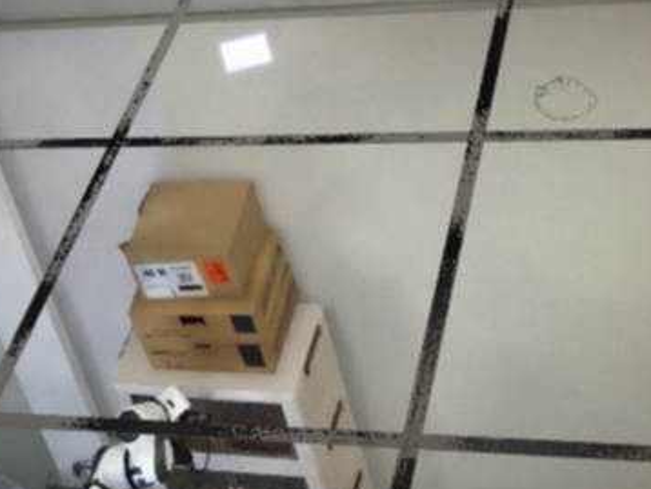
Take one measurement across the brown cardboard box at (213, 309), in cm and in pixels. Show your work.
Actual span ≈ 36.7 cm
Edges: (140, 343), (281, 279)
Span in the image = √((281 - 140)² + (343 - 279)²) = 155 px
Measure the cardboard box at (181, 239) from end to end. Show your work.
Actual span ≈ 32.4 cm
Edges: (129, 239), (263, 239)
Span in the image = 263 - 129 = 134 px
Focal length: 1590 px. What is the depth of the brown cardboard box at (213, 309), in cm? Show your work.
Distance = focal length × actual span / span in the image = 1590 × 36.7 / 155 = 376.5 cm
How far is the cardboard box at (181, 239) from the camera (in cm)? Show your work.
Distance = focal length × actual span / span in the image = 1590 × 32.4 / 134 = 384.4 cm
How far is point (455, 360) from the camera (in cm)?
393.8
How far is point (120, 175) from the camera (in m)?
3.856
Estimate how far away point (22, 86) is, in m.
3.762
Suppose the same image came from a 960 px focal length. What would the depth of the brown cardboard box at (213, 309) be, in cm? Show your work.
Distance = focal length × actual span / span in the image = 960 × 36.7 / 155 = 227.3 cm
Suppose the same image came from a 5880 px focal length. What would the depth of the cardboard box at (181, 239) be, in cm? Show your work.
Distance = focal length × actual span / span in the image = 5880 × 32.4 / 134 = 1421.7 cm
